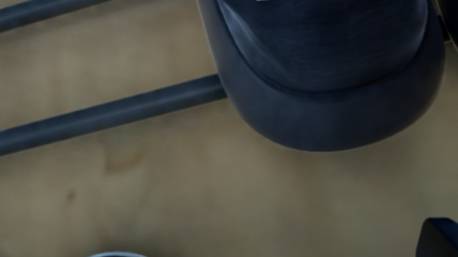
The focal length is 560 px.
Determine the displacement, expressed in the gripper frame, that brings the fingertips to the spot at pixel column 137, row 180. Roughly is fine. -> Left: 2 cm, down: 9 cm, forward: 15 cm.
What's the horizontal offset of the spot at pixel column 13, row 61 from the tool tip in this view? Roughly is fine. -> Left: 10 cm.
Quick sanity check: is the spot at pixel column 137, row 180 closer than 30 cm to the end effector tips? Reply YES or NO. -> YES.
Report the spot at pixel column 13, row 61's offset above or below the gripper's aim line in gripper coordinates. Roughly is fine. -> Down: 5 cm.
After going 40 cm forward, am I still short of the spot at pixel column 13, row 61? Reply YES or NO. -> NO.
